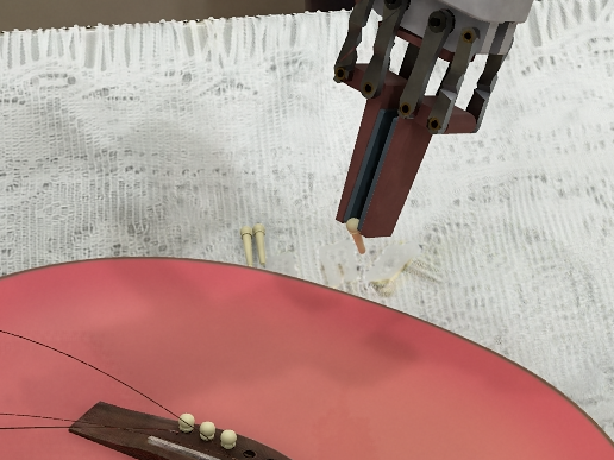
Would you say pixel x=446, y=363 is behind pixel x=94, y=136, depth-wise, from the camera's view? Reply YES or NO.
NO
Would you say pixel x=193, y=309 is behind pixel x=300, y=81, depth-wise, from the camera's view? Reply YES or NO.
NO
Would you say pixel x=99, y=273 is behind pixel x=296, y=150, depth-wise, from the camera's view? Reply YES or NO.
NO
Report the point-to-point distance between pixel x=99, y=273 and pixel x=296, y=150. Answer in a sentence.
Pixel x=296, y=150 lies at a distance from pixel x=99, y=273 of about 0.29 metres.
How far from the camera would you say pixel x=280, y=346 is? Answer in a sentence.
Pixel x=280, y=346 appears at a camera distance of 1.49 metres.
